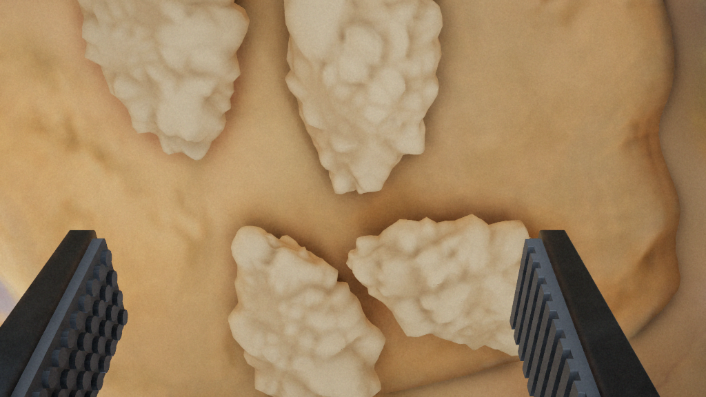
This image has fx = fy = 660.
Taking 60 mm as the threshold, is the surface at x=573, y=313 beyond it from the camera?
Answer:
Yes
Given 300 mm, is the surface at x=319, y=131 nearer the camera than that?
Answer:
Yes
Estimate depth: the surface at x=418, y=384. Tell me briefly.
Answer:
Measured from the camera, the surface at x=418, y=384 is 323 mm away.
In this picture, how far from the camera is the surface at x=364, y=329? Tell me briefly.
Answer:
The surface at x=364, y=329 sits 282 mm from the camera.
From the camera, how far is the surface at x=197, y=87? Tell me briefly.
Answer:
The surface at x=197, y=87 has a depth from the camera of 235 mm.
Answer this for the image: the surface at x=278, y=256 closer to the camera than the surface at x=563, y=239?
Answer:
No
